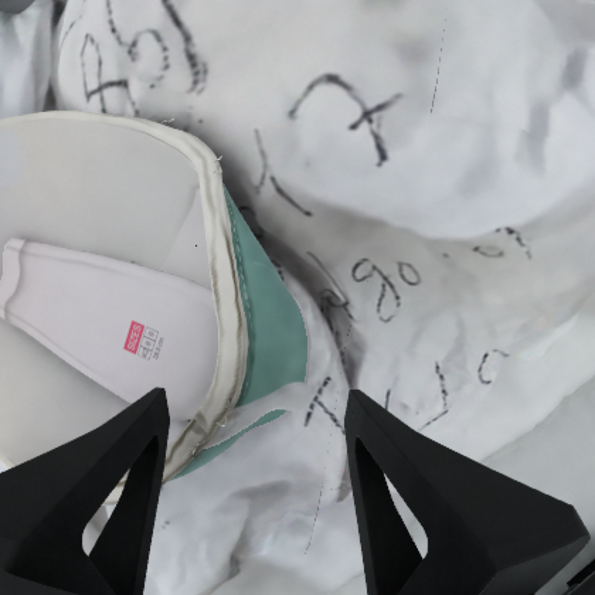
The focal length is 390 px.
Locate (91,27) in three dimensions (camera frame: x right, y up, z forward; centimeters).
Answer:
(-9.4, 12.4, 13.4)

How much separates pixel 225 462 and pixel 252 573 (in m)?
0.08

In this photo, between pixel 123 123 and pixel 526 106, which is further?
pixel 123 123

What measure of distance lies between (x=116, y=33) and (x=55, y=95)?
0.09 metres

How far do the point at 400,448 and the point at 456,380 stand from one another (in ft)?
0.51

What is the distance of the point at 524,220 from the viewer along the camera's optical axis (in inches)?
5.20

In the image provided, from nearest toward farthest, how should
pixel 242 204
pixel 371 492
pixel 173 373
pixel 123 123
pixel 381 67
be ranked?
pixel 371 492 → pixel 381 67 → pixel 123 123 → pixel 242 204 → pixel 173 373

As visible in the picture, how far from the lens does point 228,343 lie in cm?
12.2

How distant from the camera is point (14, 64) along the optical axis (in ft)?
0.58

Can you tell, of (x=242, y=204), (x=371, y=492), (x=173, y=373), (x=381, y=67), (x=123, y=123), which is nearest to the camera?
(x=371, y=492)

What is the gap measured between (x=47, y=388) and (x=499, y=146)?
280 millimetres

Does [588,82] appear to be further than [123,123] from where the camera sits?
No

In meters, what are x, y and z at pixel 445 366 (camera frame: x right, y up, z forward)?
(0.084, -0.040, 0.211)

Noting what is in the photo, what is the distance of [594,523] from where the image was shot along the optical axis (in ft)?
0.98

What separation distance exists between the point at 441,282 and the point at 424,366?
0.06m

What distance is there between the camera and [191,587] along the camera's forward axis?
200mm

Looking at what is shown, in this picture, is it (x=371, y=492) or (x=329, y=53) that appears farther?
(x=329, y=53)

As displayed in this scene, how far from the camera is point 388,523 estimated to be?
0.09m

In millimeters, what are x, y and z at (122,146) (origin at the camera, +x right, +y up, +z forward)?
(-85, 73, 169)

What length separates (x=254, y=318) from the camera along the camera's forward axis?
13.5cm

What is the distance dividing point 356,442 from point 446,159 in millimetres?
101

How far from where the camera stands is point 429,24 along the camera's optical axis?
10.7 cm

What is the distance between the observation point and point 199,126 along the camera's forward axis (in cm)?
16.0
